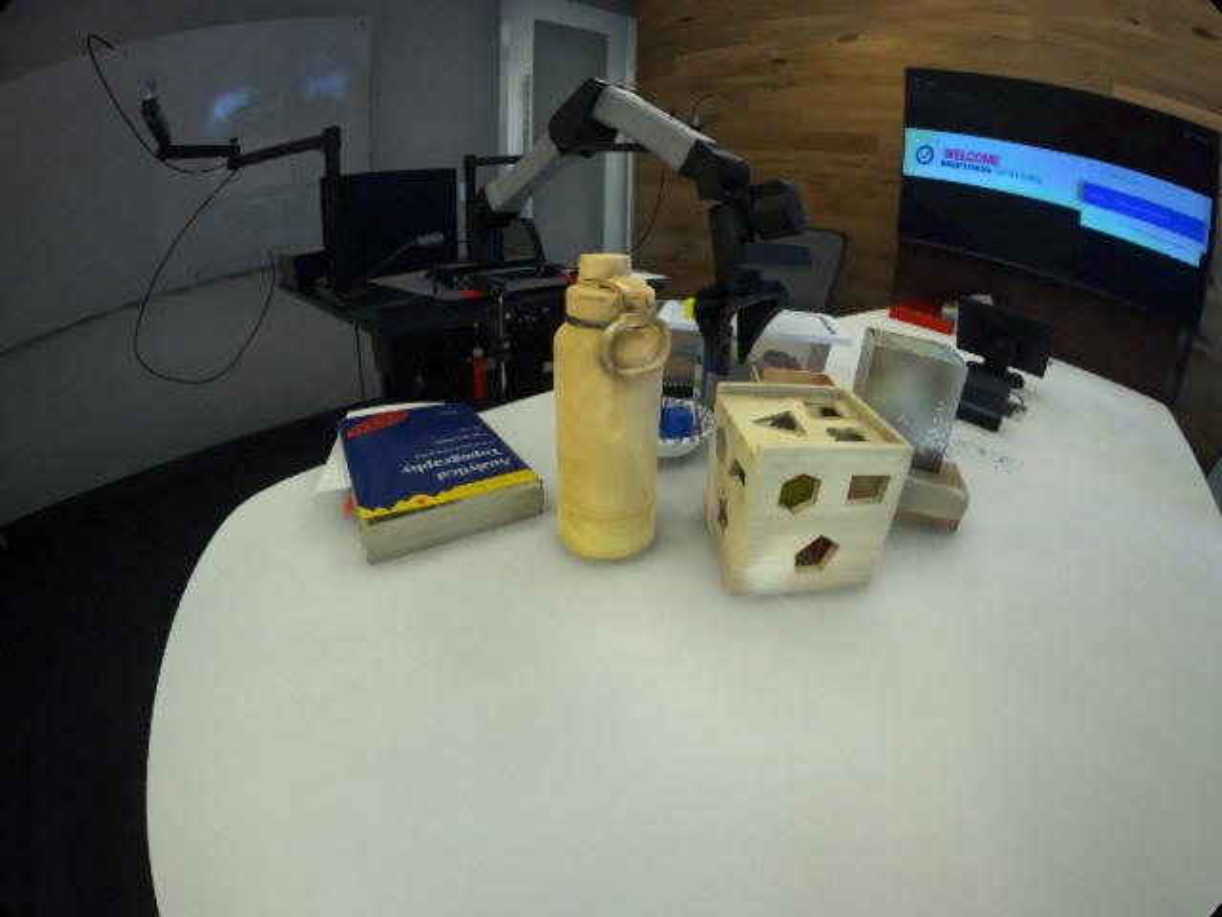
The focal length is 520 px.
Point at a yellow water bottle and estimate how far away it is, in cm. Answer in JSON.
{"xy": [623, 518], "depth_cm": 44.3}
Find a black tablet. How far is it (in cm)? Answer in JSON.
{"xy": [978, 333], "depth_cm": 105.1}
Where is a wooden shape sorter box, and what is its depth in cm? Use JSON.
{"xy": [865, 478], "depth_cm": 43.0}
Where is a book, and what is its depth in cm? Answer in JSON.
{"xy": [436, 461], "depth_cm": 53.0}
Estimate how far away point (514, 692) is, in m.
0.332
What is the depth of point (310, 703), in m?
0.300
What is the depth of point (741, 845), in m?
0.230
